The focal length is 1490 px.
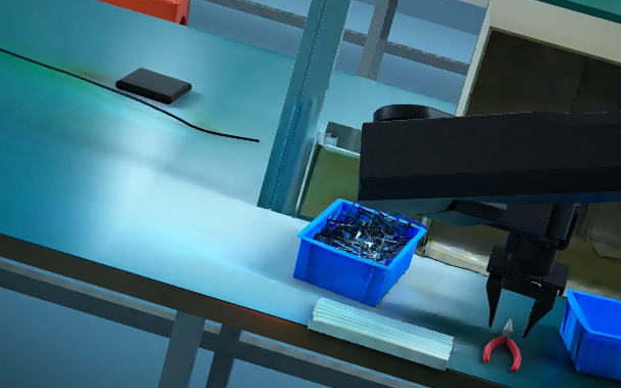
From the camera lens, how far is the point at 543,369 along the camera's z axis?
191.0 centimetres

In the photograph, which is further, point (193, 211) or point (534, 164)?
point (193, 211)

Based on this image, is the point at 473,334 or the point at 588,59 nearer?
the point at 473,334

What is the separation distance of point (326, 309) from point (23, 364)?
1363mm

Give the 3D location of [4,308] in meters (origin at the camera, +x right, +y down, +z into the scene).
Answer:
(-0.675, 0.253, 3.285)

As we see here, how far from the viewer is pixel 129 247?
1.937 metres

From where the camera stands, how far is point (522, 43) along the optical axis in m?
2.321

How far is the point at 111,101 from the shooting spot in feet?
8.144

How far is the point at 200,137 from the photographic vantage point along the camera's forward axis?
242.6cm

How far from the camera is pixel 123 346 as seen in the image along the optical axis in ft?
10.699

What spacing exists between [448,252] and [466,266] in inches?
1.80

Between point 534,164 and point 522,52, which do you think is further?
point 522,52

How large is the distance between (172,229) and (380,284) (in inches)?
11.89

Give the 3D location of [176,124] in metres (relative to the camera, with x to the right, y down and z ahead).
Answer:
(-0.221, -0.115, 2.459)

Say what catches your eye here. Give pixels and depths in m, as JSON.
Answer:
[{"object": "blue bin", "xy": [321, 264], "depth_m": 1.957}, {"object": "red handled pliers", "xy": [498, 341], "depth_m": 1.933}, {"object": "black rectangular slab", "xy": [153, 81], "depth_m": 2.595}]

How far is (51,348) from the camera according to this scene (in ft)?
10.394

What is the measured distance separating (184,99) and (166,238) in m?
0.642

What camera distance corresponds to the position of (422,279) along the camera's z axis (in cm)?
209.1
